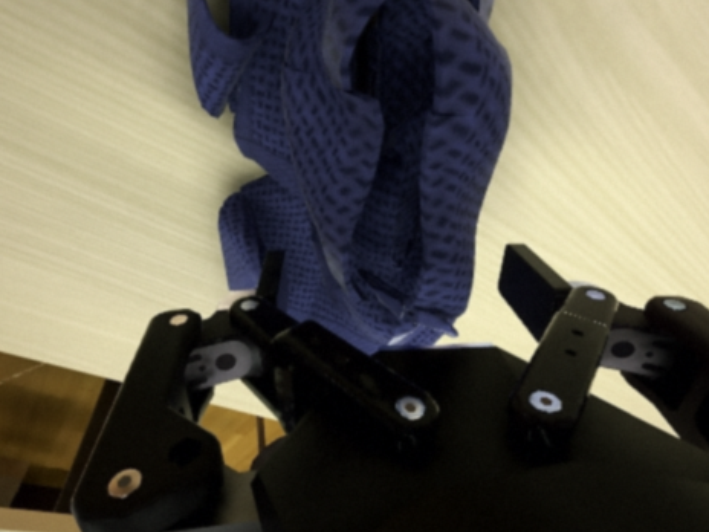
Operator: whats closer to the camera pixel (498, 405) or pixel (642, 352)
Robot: pixel (498, 405)
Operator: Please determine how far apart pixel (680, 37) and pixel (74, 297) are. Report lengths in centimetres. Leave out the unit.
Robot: 32.7
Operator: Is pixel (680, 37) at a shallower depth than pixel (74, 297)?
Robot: yes
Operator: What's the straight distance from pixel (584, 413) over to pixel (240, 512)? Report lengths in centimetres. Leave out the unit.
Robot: 6.9
